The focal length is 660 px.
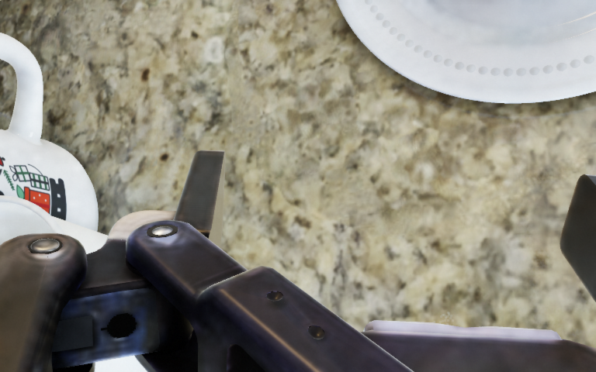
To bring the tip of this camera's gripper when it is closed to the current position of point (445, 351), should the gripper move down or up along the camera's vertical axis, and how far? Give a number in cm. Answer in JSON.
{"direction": "down", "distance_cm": 2.8}

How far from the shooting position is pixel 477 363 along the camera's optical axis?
94 mm

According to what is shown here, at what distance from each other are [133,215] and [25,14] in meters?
0.337

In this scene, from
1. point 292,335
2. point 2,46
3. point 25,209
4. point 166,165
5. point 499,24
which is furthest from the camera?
point 166,165

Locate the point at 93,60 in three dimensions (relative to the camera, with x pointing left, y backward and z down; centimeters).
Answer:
(11.9, -38.2, -7.3)

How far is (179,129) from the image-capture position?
0.346 m

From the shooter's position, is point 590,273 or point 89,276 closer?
point 89,276

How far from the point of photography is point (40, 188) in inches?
12.52

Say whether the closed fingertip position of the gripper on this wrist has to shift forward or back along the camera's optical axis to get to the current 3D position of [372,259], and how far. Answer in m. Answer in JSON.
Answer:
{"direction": "forward", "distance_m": 0.116}

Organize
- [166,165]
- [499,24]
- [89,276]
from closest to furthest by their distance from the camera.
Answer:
[89,276] < [499,24] < [166,165]

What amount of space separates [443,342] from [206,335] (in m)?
0.035

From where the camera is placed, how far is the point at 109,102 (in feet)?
1.214

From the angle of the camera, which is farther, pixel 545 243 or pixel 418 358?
pixel 545 243

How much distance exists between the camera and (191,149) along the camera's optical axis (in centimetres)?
34.1

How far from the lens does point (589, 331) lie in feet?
0.816

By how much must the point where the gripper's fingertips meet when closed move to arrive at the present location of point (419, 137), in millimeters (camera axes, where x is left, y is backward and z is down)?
(-29, -119, -18)

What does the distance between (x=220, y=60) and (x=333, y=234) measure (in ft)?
0.376

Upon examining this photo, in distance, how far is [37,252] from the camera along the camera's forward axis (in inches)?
4.12

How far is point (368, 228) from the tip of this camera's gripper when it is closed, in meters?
0.122

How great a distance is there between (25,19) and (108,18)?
0.068 meters

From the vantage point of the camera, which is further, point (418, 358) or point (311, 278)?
point (311, 278)

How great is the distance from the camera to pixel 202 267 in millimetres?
105

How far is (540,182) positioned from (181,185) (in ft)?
0.573

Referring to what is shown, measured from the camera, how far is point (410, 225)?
28.5 centimetres

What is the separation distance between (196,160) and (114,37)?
0.259 metres

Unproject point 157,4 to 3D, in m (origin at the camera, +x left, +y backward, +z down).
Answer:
(0.079, -0.370, -0.103)

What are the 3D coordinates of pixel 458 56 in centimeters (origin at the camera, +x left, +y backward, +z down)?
(-6.8, -28.0, -5.5)
